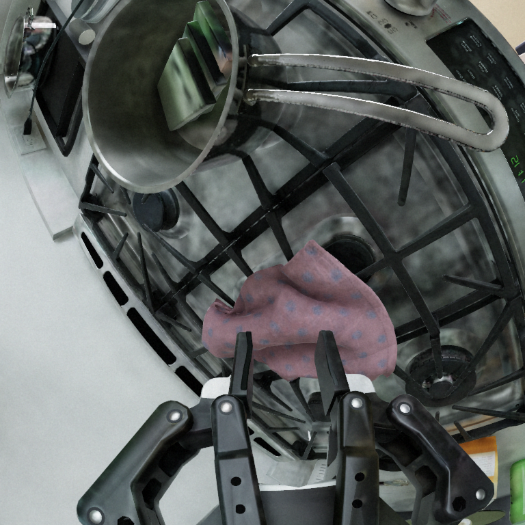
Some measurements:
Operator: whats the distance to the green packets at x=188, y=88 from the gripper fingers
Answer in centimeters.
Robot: approx 18 centimeters
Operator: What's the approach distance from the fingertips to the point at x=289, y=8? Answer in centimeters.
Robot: Around 15 centimeters forward.
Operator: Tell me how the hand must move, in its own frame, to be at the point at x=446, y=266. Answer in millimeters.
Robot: The TCP reaches the point at x=446, y=266 after a tool-frame translation of 215 millimeters to the right, 32 millimeters down and 140 millimeters forward.
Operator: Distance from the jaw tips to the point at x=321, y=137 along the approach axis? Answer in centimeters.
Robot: I'd say 21 centimeters.
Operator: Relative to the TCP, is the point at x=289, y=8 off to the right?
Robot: yep
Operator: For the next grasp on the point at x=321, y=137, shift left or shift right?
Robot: Right.
